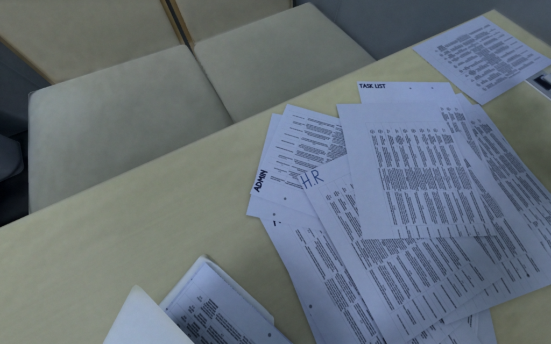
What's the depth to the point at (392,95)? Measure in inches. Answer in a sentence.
The point at (392,95) appears at a camera distance of 15.9 inches.
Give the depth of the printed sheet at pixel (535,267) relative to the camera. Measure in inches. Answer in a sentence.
In this image, the depth of the printed sheet at pixel (535,267) is roughly 11.0 inches.
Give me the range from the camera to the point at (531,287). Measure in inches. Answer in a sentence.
Looking through the camera, the point at (531,287) is about 10.6 inches away.
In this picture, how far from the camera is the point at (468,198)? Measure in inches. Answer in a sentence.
The depth of the point at (468,198) is 12.2 inches.
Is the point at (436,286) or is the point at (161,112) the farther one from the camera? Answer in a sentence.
Between the point at (161,112) and the point at (436,286), the one that lies farther from the camera is the point at (161,112).
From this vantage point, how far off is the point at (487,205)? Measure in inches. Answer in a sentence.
The distance from the camera to the point at (487,205) is 12.2 inches.
